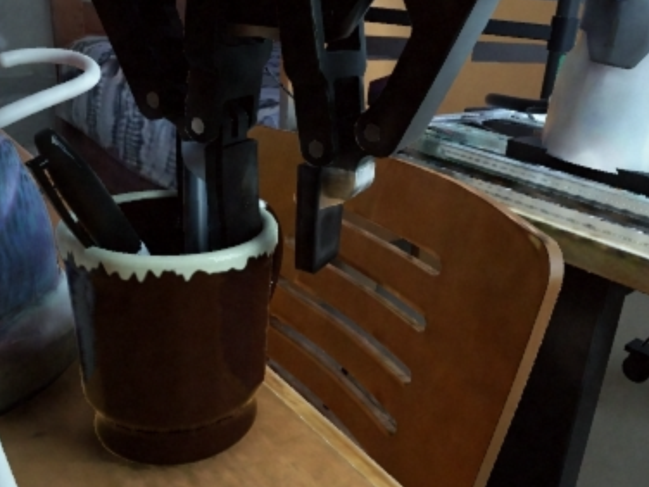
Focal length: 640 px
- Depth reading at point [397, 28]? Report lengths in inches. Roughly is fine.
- Its depth is about 68 in.
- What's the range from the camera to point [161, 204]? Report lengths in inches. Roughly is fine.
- Approximately 11 in.
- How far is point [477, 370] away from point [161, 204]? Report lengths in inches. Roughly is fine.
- Roughly 8 in in a straight line.
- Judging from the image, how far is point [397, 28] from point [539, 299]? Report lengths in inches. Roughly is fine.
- Around 61 in.
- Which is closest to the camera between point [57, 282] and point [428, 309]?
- It's point [57, 282].
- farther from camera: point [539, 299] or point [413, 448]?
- Point [413, 448] is deeper.
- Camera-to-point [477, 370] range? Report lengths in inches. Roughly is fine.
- Estimated at 14 in.
